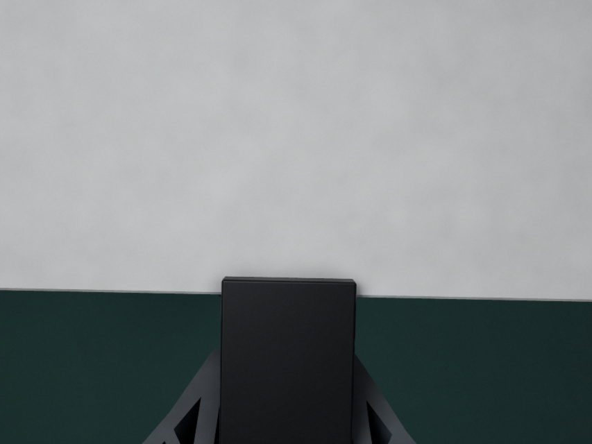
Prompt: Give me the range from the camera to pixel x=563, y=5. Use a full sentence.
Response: Along the camera's viewing axis, pixel x=563, y=5 is 8.2 centimetres out.

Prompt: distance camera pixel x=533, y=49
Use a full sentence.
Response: From the lens, pixel x=533, y=49 is about 8.2 centimetres away.

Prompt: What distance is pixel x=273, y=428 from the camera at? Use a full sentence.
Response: Along the camera's viewing axis, pixel x=273, y=428 is 8.3 centimetres out.

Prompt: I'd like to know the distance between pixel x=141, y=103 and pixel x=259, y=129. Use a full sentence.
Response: A string stretched from pixel x=141, y=103 to pixel x=259, y=129 would measure 1.2 centimetres.

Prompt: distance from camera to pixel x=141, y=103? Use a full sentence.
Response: The depth of pixel x=141, y=103 is 8.2 centimetres.

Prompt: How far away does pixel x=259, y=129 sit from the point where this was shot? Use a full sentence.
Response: Measured from the camera, pixel x=259, y=129 is 8.2 centimetres away.

